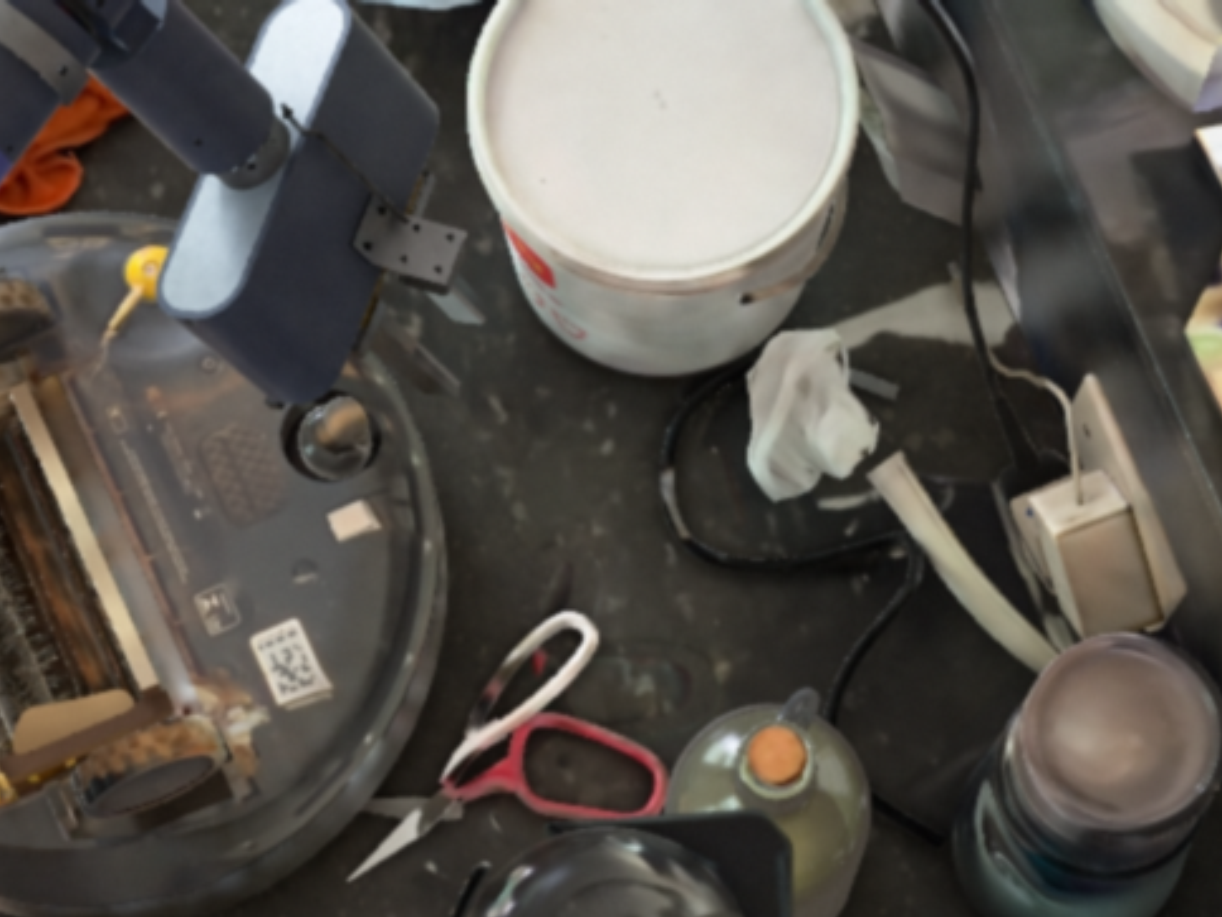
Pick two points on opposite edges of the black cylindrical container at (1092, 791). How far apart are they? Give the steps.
True size ≈ 10.0 cm
Edge pixels: (993, 742), (1191, 841)
Size in pixels = sqrt((1191 - 993)^2 + (841 - 742)^2) = 221 px
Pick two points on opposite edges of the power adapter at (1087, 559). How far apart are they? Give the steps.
True size ≈ 4.8 cm
Edge pixels: (1050, 571), (1143, 543)
Size in pixels = sqrt((1143 - 1050)^2 + (571 - 543)^2) = 97 px
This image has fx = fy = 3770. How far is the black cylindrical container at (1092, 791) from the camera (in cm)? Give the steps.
Distance = focal length * true size / size in pixels = 3770 * 10.0 / 221 = 170.6 cm
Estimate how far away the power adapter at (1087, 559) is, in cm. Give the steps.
Distance = focal length * true size / size in pixels = 3770 * 4.8 / 97 = 186.6 cm
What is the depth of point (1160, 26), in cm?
166.5
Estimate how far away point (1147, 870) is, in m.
1.706
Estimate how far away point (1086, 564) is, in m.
1.768
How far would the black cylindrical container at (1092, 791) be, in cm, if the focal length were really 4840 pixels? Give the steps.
Distance = focal length * true size / size in pixels = 4840 * 10.0 / 221 = 219.0 cm
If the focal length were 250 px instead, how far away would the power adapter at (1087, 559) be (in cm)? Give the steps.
Distance = focal length * true size / size in pixels = 250 * 4.8 / 97 = 12.4 cm
